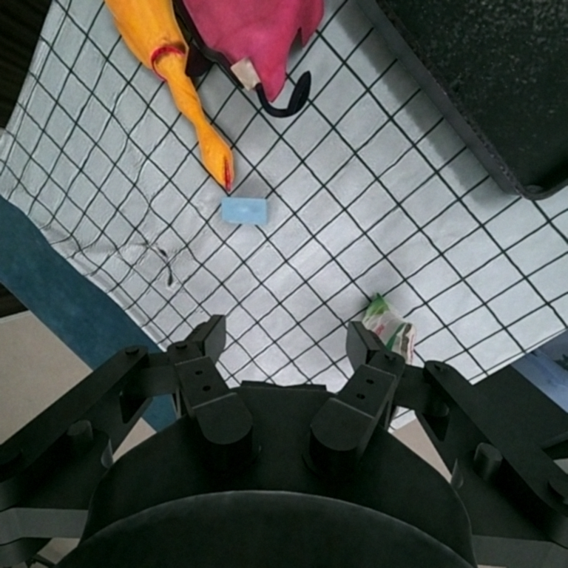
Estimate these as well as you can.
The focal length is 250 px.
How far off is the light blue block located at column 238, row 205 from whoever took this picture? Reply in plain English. Around 26.5 cm.
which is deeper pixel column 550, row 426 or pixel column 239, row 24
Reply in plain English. Pixel column 550, row 426 is further away.
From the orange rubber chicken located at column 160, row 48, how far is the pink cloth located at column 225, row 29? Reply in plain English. They're about 7.4 cm apart.
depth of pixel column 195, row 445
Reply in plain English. About 6.3 cm from the camera.
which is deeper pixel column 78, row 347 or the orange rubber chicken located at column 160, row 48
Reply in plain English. Pixel column 78, row 347 is more distant.
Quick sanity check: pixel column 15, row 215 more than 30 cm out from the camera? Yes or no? yes
